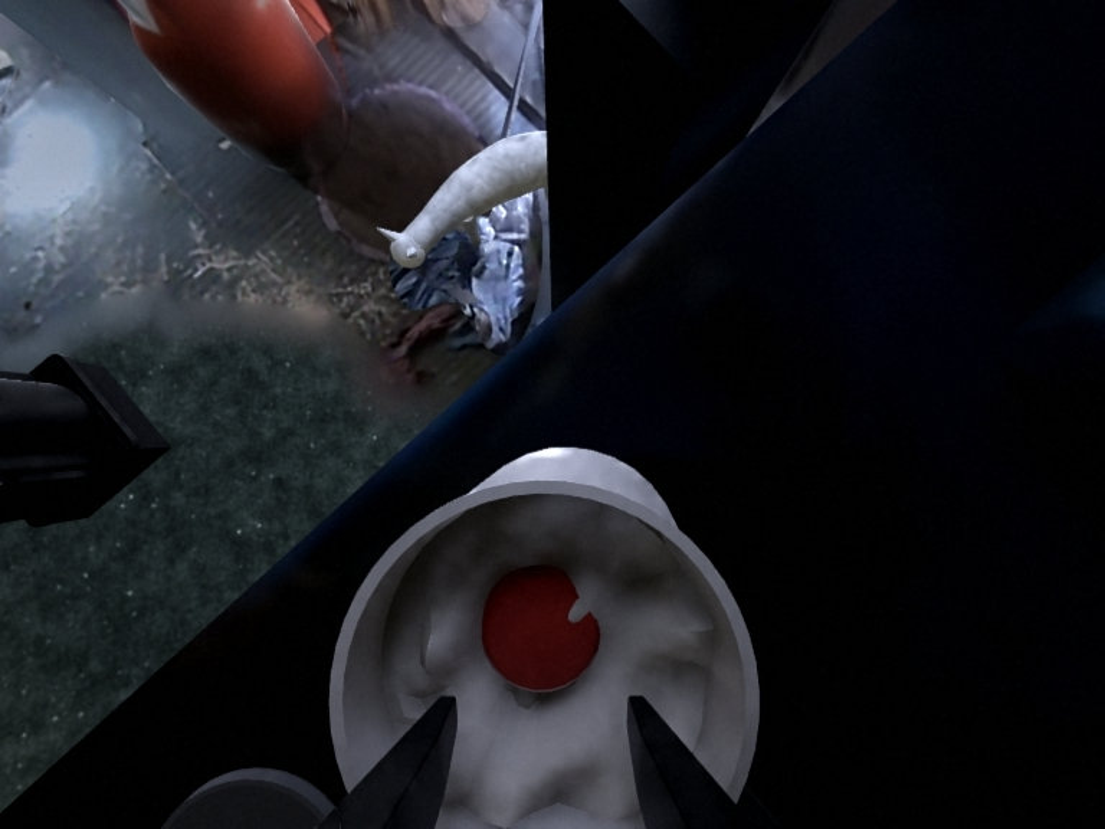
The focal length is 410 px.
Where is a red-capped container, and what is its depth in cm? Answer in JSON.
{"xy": [525, 655], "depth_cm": 13.1}
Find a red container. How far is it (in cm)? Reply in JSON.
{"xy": [245, 84], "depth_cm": 80.3}
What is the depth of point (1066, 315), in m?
0.222
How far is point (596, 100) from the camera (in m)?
0.318
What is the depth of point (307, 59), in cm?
87.2
